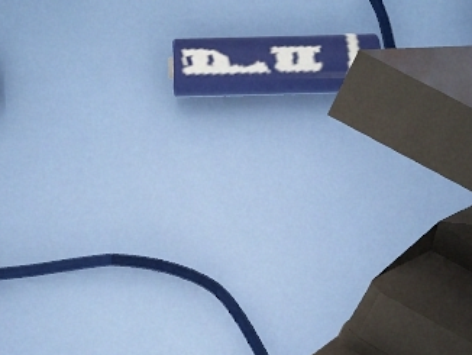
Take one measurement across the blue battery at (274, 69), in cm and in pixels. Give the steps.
Actual size ~ 1.4 cm
Endpoints: (273, 36), (275, 95)
Apparent size = sqrt((275 - 273)**2 + (95 - 36)**2) = 59 px
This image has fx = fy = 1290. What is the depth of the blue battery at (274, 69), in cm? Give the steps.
Distance = focal length * actual size / apparent size = 1290 * 1.4 / 59 = 30.6 cm
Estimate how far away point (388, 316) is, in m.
0.126
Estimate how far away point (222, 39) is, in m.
0.307
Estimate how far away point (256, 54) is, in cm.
30.4
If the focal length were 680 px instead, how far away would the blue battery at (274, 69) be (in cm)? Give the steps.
Distance = focal length * actual size / apparent size = 680 * 1.4 / 59 = 16.1 cm
